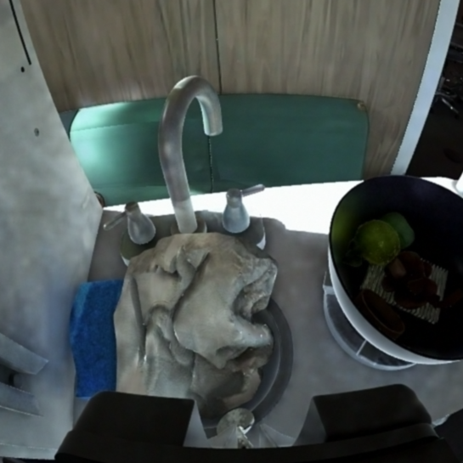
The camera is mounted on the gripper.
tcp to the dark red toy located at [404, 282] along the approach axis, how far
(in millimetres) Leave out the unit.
88

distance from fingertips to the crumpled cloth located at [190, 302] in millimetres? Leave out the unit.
116

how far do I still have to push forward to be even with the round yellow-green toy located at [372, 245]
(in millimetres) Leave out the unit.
117

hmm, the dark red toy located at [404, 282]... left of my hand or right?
right

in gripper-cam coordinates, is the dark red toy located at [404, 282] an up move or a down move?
up

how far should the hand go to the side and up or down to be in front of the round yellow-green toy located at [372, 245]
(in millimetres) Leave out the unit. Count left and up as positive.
[-107, 69]

